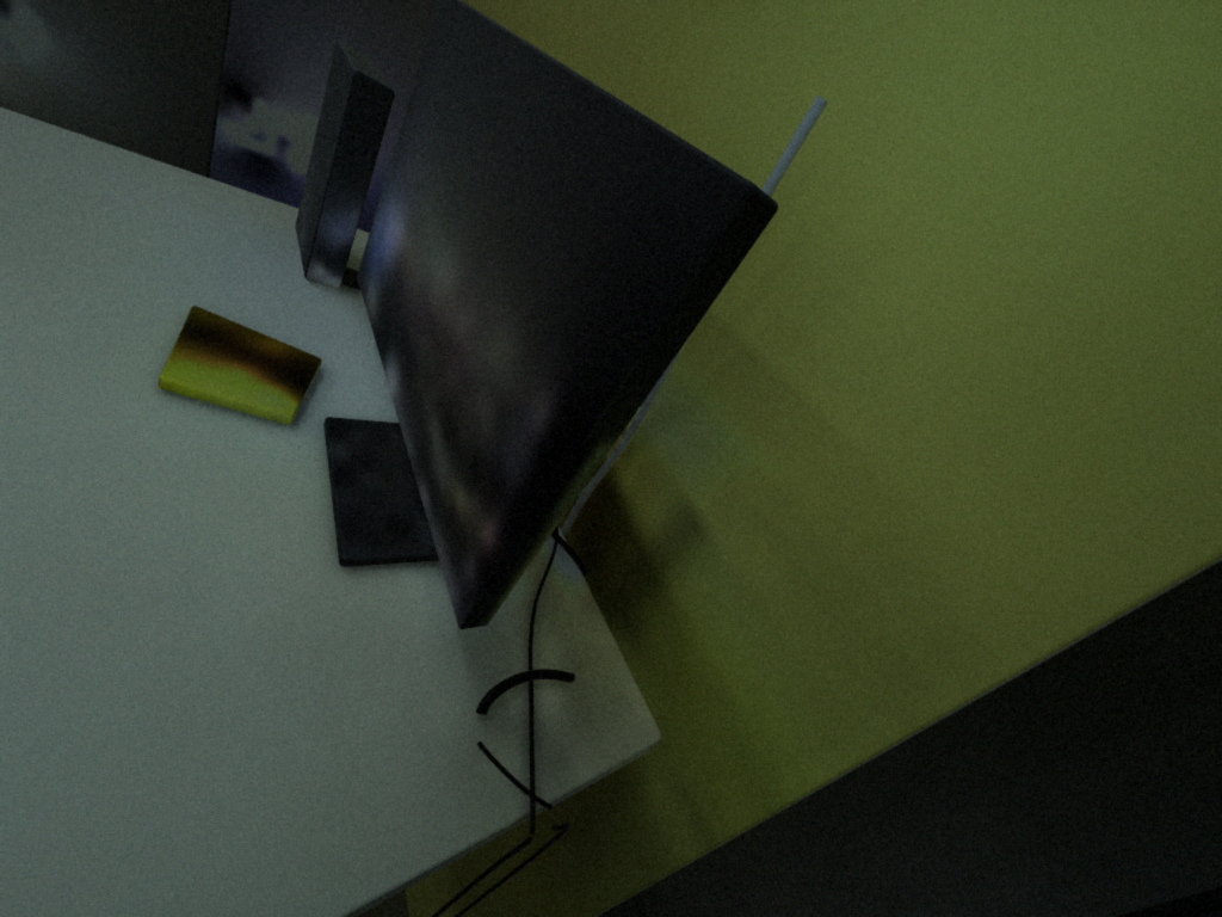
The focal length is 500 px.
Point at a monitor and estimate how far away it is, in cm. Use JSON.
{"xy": [563, 305], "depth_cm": 29.4}
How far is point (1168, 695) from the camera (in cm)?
47.3
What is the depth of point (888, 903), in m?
0.628
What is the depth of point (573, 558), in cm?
53.2
